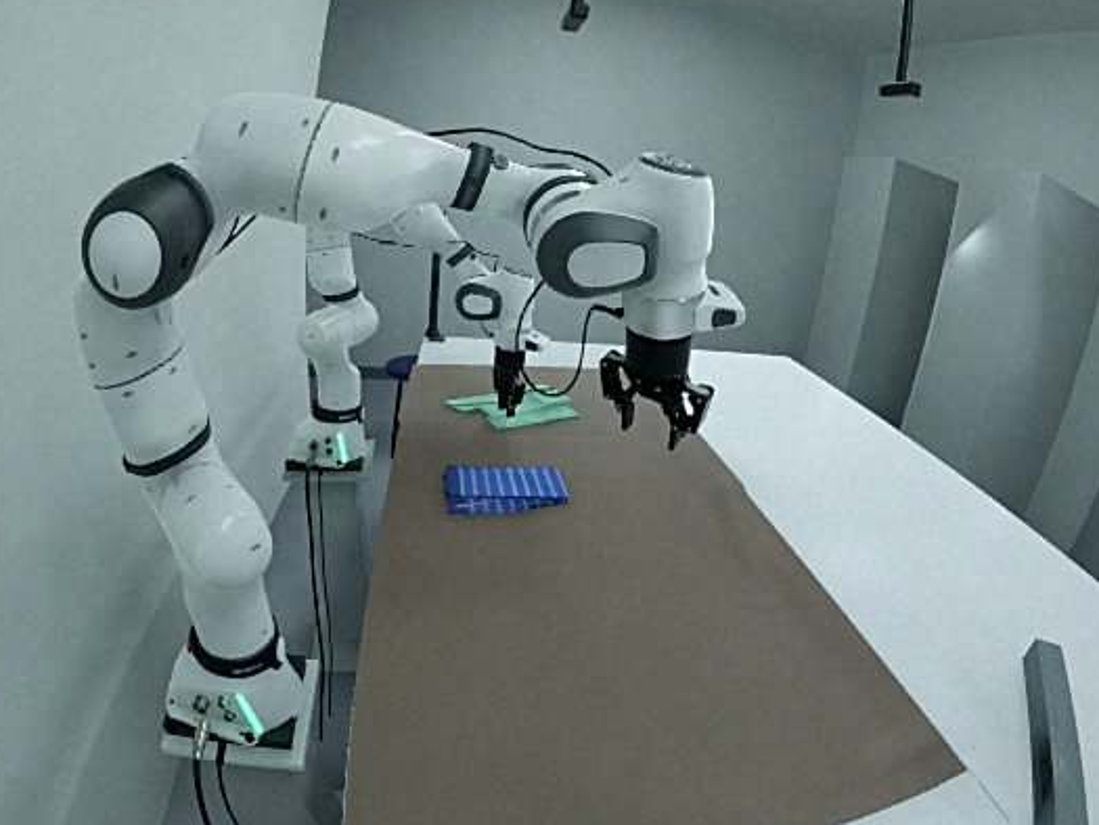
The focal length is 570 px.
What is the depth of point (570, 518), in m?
1.071
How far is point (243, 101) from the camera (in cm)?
34.3
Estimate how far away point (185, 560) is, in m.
0.454
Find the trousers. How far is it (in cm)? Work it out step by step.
Location: (465, 491)
Opposite edges: (443, 489), (564, 489)
Apparent size = 564 - 443 = 121 px
Physical size ≈ 24.1 cm
Depth = focal length * physical size / apparent size = 570 * 24.1 / 121 = 113.5 cm
